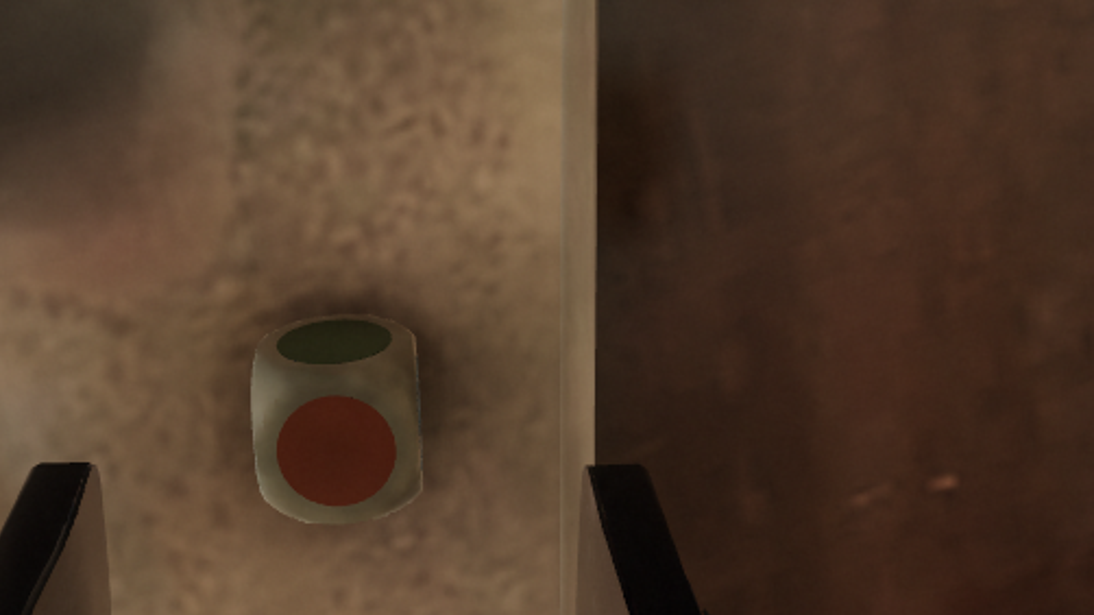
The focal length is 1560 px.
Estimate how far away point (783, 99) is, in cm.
21.0
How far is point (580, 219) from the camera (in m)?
0.209
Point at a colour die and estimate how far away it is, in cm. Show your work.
Position in the image: (358, 424)
Edges: (331, 316), (341, 523)
Apparent span = sqrt((341 - 331)**2 + (523 - 316)**2) = 207 px
True span ~ 2.8 cm
Distance from the camera = focal length * true span / apparent span = 1560 * 2.8 / 207 = 21.1 cm
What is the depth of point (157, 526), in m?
0.222
